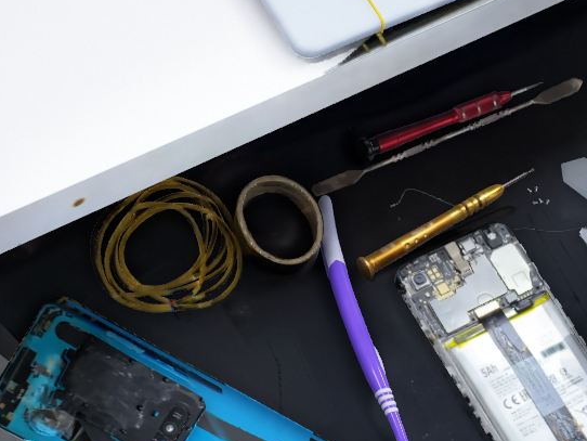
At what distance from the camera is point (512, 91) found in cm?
88.9

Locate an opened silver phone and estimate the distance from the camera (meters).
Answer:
(516, 350), 0.809 meters

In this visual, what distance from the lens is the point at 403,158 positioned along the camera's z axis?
0.862m

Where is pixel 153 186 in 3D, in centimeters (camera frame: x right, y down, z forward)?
(-7.1, -1.7, 83.1)

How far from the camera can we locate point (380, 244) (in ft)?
2.745

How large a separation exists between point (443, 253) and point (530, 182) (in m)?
0.069

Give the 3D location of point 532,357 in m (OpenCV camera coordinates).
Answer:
(0.119, 0.068, 0.809)

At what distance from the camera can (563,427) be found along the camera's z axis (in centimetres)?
79.4

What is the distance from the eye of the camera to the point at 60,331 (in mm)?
795

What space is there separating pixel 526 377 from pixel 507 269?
0.059 metres

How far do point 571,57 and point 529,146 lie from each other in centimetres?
6.5

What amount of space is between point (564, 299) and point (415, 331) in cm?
8.1

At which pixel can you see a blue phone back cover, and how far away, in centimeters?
(242,439), 77.9 centimeters

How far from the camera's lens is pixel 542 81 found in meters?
0.894

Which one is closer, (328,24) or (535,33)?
(328,24)

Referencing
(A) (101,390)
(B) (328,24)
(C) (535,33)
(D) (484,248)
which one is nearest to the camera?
(B) (328,24)

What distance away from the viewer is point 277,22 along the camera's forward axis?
66.0cm

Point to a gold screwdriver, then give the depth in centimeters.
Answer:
[404, 245], 82.8 centimeters

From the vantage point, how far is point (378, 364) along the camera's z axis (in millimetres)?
795

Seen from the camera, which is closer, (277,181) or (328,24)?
(328,24)
